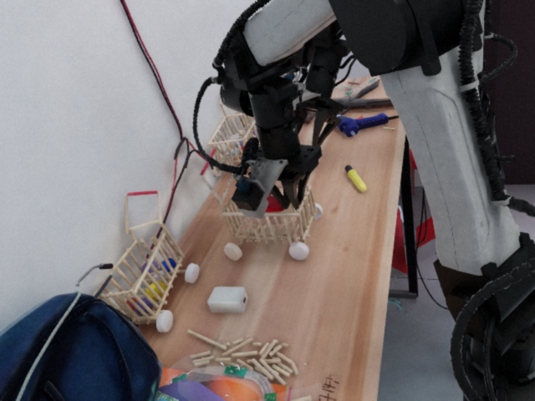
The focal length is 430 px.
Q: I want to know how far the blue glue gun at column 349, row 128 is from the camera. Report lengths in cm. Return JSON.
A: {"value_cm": 95.7}
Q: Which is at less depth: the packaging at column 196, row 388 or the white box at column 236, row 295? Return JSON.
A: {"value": "packaging"}
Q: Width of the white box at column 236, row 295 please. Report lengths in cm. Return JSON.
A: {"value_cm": 3.7}
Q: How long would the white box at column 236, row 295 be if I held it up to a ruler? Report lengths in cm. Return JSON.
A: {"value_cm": 5.7}
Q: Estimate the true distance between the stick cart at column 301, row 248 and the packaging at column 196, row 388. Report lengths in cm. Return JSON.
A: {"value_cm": 25.1}
